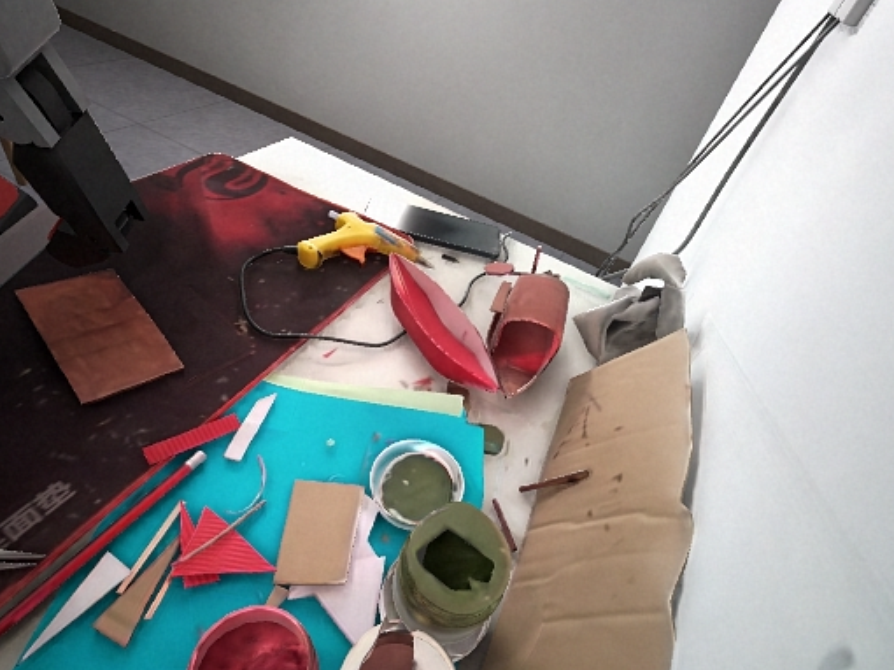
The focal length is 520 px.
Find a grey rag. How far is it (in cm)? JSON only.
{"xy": [638, 316], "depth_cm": 52.2}
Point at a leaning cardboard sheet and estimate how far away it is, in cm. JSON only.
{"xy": [579, 546], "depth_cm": 33.5}
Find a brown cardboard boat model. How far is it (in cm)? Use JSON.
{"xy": [523, 337], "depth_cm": 55.2}
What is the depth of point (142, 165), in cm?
196.6
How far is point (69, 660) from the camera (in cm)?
27.4
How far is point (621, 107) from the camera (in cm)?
185.0
